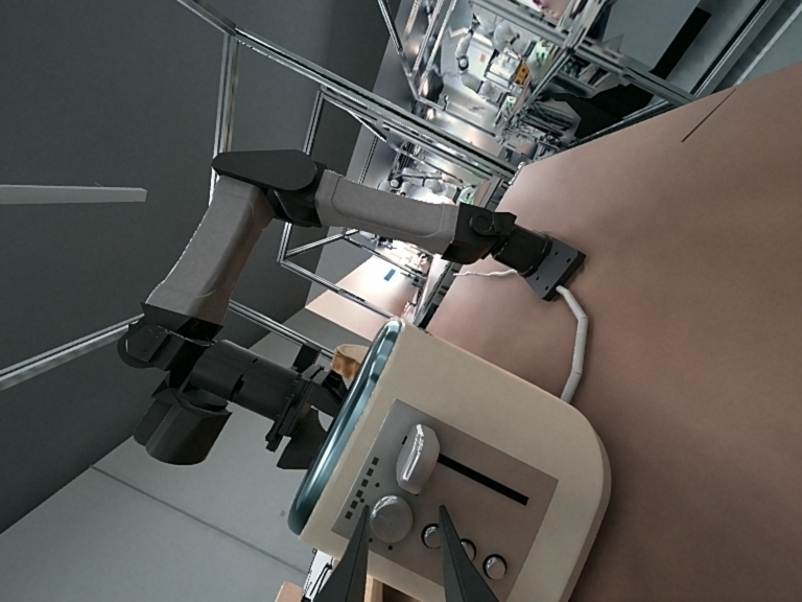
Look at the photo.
Q1. In camera terms, does the TCP go up or down to point at the toaster cord at <571, 383>?
A1. Up, toward the toaster cord at <571, 383>.

Q2. Left/right offset of the toaster cord at <571, 383> with respect to the end effector?
A2. Should be 148 mm right.

Q3. Along the gripper's forward direction, how far do the fingertips have left to the toaster cord at <571, 383>?
A3. 93 mm ahead.

Q4. How far are the pincers' tips from the spot at <497, 465>?
A4. Close to 58 mm.

